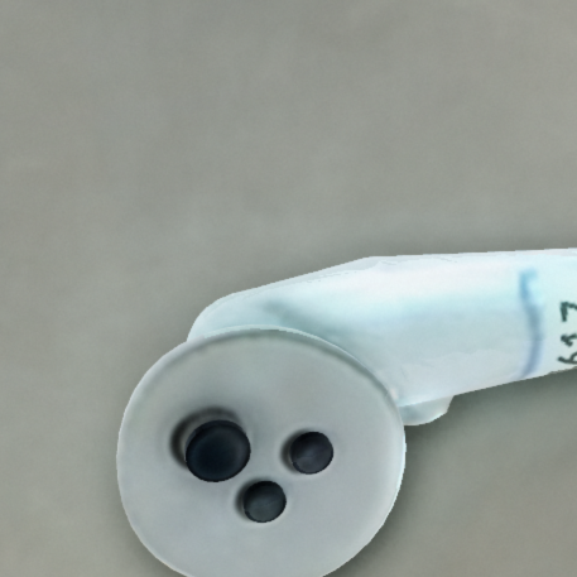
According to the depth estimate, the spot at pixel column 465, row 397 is 25.9 cm from the camera.
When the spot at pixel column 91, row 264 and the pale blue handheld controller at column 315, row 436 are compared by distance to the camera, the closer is the pale blue handheld controller at column 315, row 436.
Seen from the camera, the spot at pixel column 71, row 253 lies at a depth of 27.0 cm.
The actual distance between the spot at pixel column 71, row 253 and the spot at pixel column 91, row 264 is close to 0.6 cm.
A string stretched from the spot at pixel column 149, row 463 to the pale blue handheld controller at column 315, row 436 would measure 3.4 cm.
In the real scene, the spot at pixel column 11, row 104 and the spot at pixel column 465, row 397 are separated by 14.1 cm, point to point.
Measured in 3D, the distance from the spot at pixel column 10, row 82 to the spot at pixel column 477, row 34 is 12.8 cm.
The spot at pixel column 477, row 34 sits 29.1 cm from the camera.
